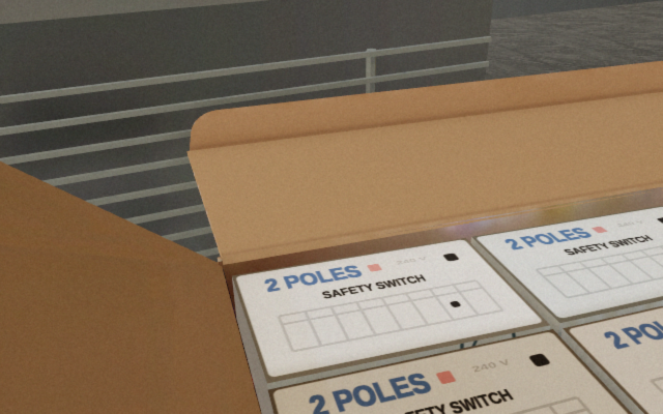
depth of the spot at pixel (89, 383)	8.6 centimetres
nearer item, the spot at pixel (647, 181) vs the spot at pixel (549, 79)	The spot at pixel (647, 181)
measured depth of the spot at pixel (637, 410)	11.3 centimetres
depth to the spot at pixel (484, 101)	33.5 centimetres
